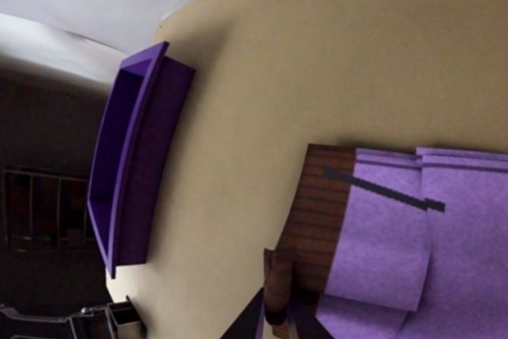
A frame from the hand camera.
Estimate the distance from the fingertips to the tub located at (112, 210).
A. 10.3 inches
B. 6.4 inches
A
